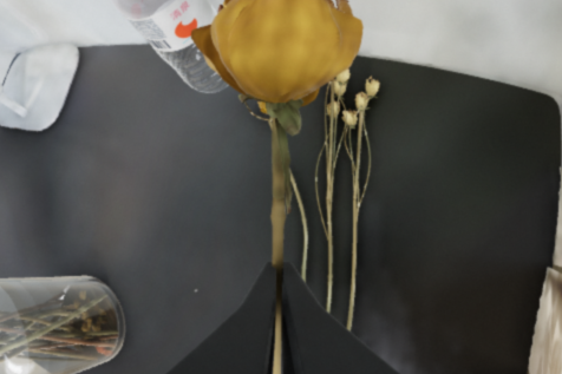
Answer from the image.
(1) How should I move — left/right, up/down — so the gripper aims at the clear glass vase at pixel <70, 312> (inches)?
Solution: left by 7.0 inches; down by 5.6 inches
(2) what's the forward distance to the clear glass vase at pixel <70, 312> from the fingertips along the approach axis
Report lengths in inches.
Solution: 3.5 inches
